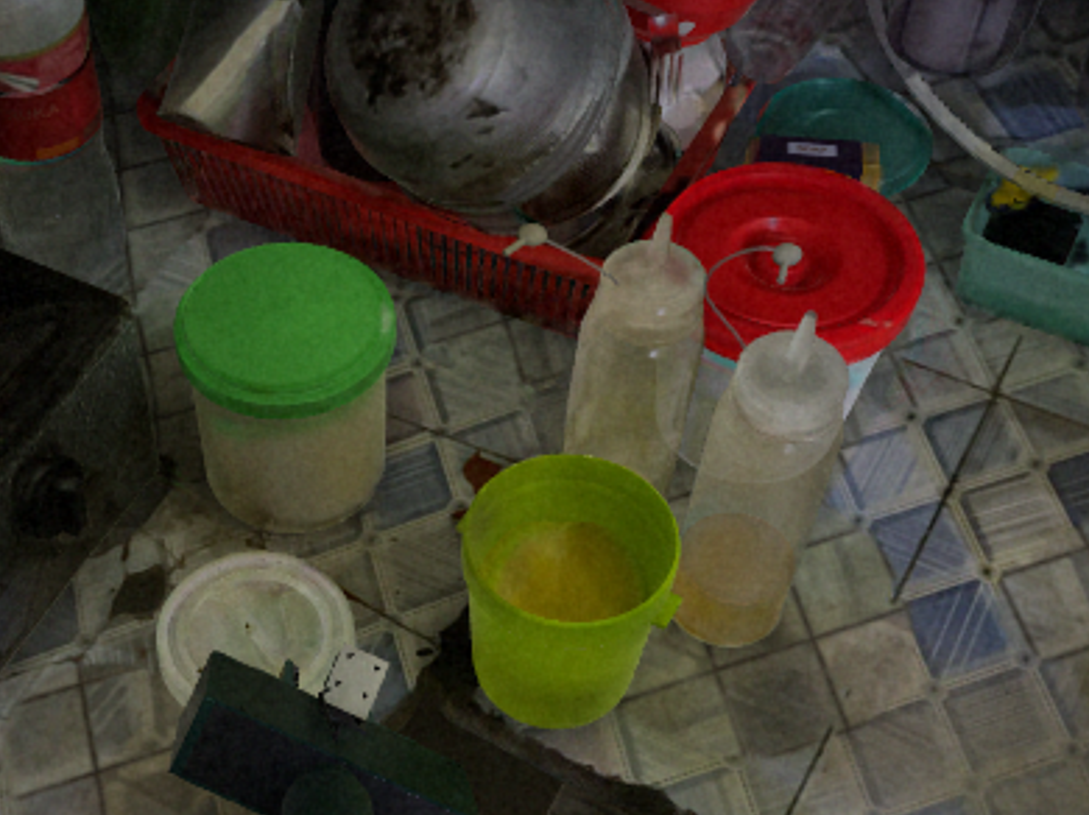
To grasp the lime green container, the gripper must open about 11.5 centimetres.
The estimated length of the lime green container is 16.2 centimetres.
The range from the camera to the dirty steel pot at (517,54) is 99.8 centimetres.
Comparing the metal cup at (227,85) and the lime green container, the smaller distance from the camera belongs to the lime green container.
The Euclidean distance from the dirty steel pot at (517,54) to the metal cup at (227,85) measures 23.6 centimetres.
